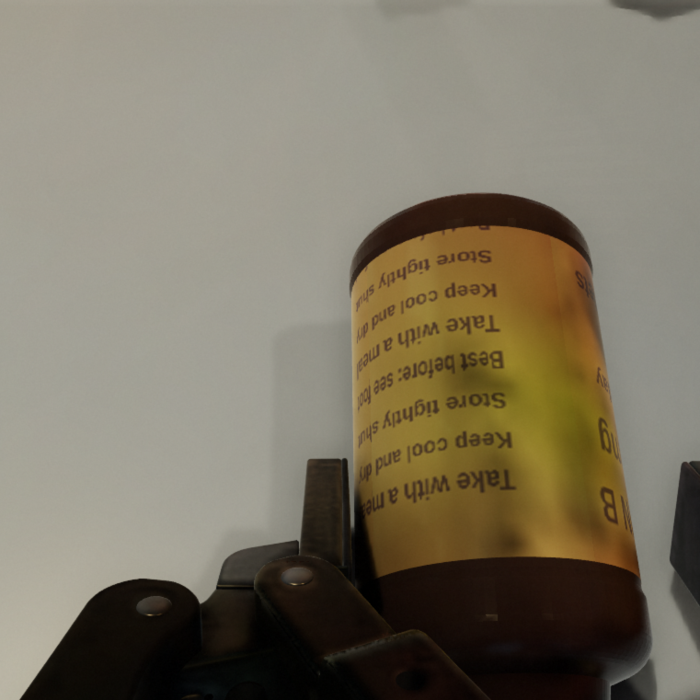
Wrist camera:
For the fingers to line up with the spot at pixel (15,120), the hand should shift 11 cm to the left.
The spot at pixel (42,206) lies to the gripper's left.
The spot at pixel (42,206) lies ahead of the gripper tips, along the gripper axis, by 7 cm.
The sideways and vertical offset from the gripper's axis to the spot at pixel (104,543) is 8 cm to the left and 1 cm down.
